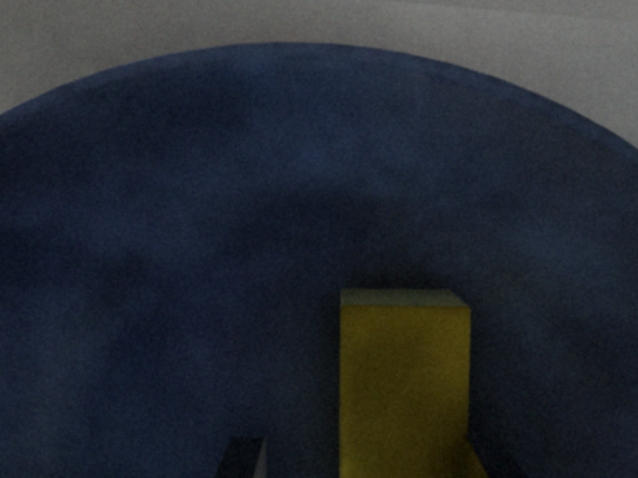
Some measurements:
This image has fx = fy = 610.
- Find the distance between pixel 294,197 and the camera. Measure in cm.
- 14.0 centimetres
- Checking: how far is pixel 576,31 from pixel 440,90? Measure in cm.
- 7.9 centimetres
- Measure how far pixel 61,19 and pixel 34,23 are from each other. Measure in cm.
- 0.6 centimetres
